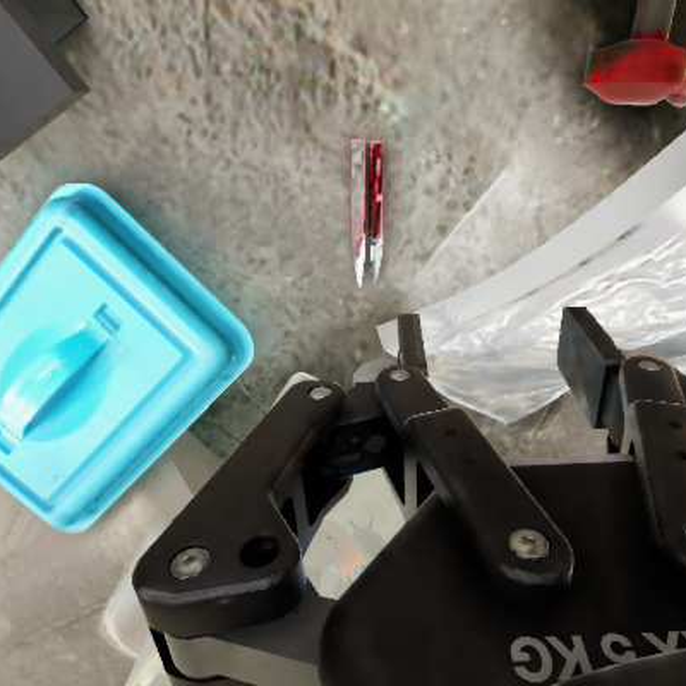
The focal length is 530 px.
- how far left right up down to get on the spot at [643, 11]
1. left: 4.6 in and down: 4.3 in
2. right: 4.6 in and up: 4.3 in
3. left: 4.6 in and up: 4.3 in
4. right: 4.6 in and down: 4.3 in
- 2
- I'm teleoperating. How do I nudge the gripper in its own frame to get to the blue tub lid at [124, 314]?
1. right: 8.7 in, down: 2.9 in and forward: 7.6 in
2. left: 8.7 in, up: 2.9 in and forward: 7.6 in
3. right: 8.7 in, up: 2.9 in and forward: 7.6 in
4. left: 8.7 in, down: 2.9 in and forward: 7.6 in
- 4
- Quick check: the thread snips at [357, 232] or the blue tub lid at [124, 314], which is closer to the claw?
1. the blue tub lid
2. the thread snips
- 2
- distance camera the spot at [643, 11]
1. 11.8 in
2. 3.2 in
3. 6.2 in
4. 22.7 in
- 1
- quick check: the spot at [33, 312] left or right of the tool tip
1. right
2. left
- 2
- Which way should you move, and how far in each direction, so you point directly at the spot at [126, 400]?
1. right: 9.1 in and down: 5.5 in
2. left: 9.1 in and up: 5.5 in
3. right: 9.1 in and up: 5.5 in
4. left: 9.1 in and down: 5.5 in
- 4
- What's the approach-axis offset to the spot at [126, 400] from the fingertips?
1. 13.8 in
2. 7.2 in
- 2
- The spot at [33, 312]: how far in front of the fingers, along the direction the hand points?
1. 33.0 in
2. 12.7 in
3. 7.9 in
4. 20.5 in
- 3
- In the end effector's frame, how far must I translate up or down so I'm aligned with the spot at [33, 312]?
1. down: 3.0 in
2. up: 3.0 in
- 1
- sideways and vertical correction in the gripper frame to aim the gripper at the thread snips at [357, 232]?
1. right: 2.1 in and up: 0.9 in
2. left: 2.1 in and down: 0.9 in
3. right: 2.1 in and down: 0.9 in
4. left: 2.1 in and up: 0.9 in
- 2
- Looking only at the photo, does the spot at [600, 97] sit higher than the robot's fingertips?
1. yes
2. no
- 1
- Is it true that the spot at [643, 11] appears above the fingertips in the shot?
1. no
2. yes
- 2
